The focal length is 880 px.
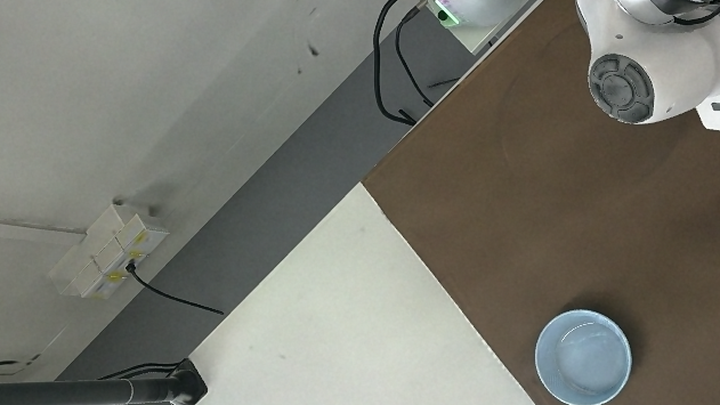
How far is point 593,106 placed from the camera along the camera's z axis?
1176mm

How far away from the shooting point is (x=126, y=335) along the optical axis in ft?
8.116

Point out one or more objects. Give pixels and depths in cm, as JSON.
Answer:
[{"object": "light blue bowl", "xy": [588, 354], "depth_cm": 112.8}]

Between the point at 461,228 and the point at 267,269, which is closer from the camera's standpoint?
the point at 461,228

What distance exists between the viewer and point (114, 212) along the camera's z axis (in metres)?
2.073

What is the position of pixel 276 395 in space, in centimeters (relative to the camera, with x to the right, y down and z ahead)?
(-12.7, 29.6, 134.5)

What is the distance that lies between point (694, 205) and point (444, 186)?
34.4 cm

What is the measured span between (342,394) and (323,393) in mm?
33

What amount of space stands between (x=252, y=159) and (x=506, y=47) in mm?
1153

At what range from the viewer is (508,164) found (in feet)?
4.007

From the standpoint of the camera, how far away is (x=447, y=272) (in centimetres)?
124.1

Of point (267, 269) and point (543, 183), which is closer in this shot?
point (543, 183)

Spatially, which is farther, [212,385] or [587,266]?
[212,385]

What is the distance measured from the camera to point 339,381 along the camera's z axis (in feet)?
4.259

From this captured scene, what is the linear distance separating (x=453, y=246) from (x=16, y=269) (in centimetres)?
124.7

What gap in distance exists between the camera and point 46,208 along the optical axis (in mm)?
1959

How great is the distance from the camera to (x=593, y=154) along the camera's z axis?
1.167 metres

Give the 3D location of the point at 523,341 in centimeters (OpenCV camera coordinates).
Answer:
(22.0, 18.7, 117.3)
